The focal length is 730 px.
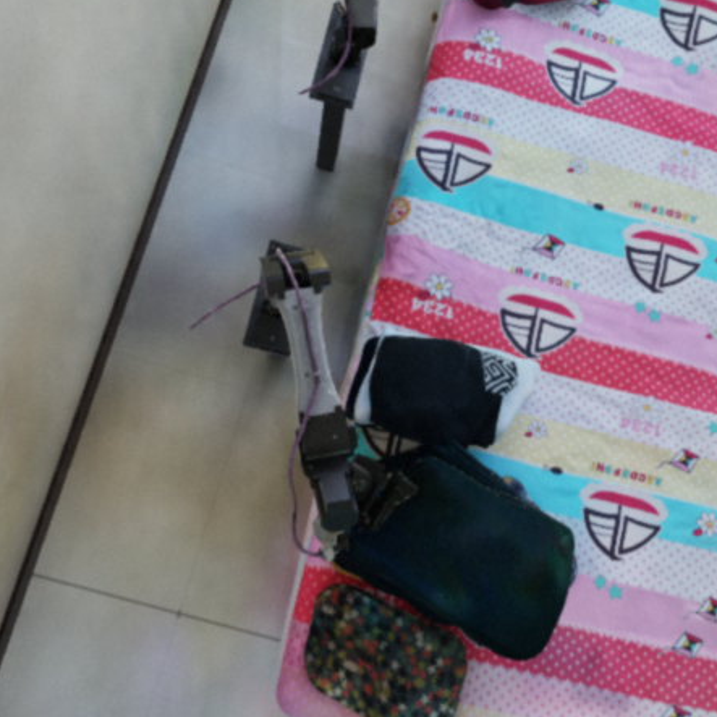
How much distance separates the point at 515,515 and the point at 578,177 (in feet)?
2.623

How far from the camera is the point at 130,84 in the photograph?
1.565 m

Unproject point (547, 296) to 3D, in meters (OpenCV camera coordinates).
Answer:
(0.408, -0.132, 1.567)

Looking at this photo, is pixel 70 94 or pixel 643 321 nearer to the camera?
pixel 70 94

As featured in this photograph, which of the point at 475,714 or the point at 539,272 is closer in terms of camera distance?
the point at 475,714

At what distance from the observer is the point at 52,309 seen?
1.486m

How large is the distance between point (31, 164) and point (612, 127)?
1208 millimetres

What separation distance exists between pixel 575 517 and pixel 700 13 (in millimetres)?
1204

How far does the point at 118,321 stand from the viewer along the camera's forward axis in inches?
76.37

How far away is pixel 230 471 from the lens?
6.281 feet

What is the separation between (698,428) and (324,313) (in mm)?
987

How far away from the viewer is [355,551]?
122.5cm

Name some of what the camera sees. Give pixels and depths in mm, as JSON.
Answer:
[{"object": "flowered blouse", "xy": [384, 688], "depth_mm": 1334}, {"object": "folded dark sweater", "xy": [521, 598], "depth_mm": 1210}]

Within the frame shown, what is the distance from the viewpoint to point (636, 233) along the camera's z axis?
1.616 meters

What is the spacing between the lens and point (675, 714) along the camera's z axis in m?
1.421

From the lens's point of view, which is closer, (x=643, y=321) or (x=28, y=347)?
(x=28, y=347)

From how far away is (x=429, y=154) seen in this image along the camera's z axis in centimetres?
158.2

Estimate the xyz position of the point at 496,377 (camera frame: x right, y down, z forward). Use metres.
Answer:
(0.255, 0.036, 1.346)
